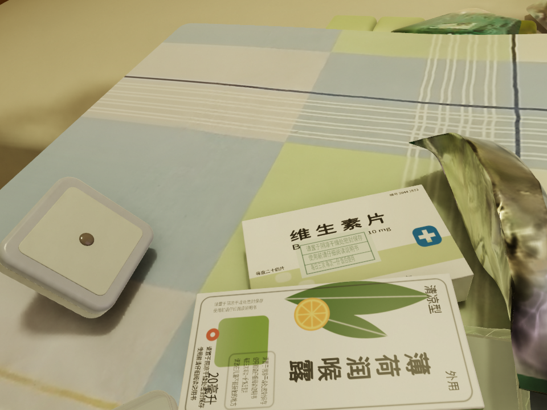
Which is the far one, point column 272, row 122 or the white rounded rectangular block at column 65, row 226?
Point column 272, row 122
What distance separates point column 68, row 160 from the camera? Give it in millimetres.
378 millimeters
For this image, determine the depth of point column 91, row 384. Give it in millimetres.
235 millimeters
